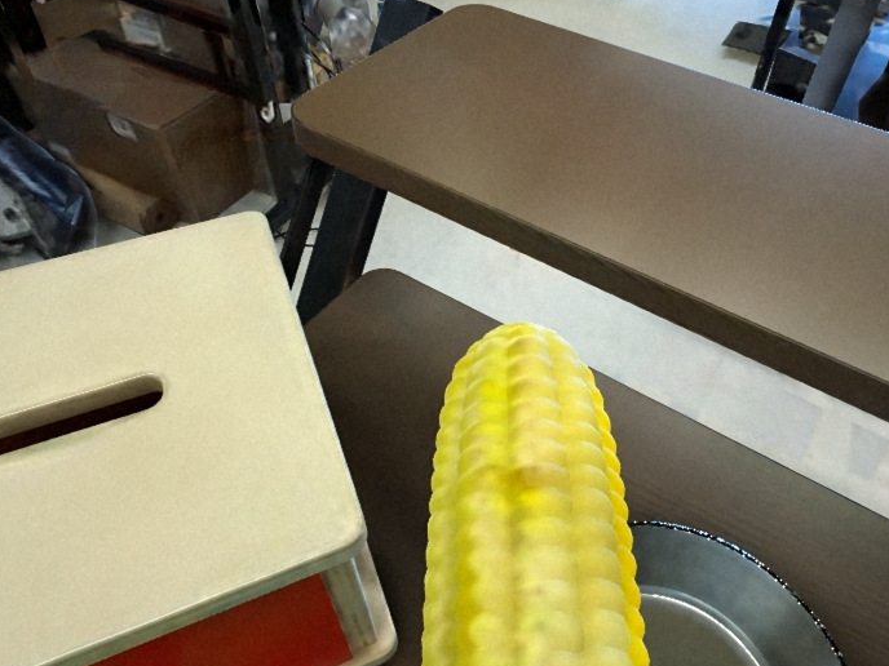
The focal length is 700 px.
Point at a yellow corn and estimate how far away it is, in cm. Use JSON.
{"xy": [514, 643], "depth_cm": 8.9}
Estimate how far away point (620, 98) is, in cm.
32.2
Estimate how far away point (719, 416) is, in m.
1.20
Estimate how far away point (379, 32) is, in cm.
38.4
